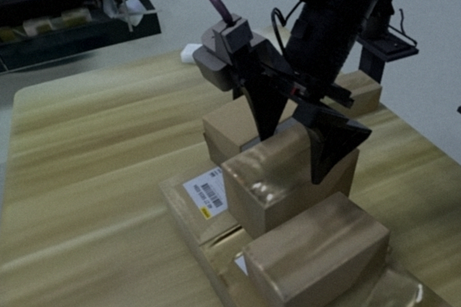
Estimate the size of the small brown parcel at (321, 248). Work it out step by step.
Actual size: about 14.3 cm
Endpoints: (260, 293), (370, 214)
Size in pixels = sqrt((370 - 260)^2 + (293 - 214)^2) = 135 px
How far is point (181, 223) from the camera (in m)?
0.48
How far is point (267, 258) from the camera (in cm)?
34.6
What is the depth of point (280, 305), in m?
0.32
